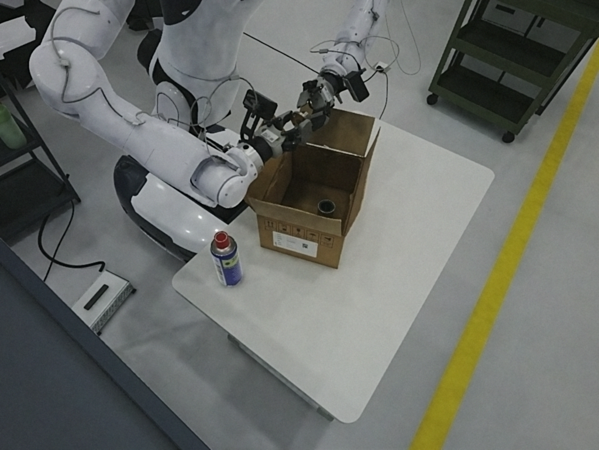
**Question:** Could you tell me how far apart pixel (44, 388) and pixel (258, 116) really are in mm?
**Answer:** 555

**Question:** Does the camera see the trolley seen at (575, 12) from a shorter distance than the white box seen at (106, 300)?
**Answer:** No.

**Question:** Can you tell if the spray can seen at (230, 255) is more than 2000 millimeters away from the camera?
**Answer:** No.

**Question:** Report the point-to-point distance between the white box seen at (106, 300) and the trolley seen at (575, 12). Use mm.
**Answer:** 2708

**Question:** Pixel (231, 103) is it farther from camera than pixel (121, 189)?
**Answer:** No.

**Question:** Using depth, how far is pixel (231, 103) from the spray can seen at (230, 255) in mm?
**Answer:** 598

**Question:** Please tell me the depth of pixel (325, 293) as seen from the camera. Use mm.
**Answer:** 982

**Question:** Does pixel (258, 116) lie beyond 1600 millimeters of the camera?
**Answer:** No.

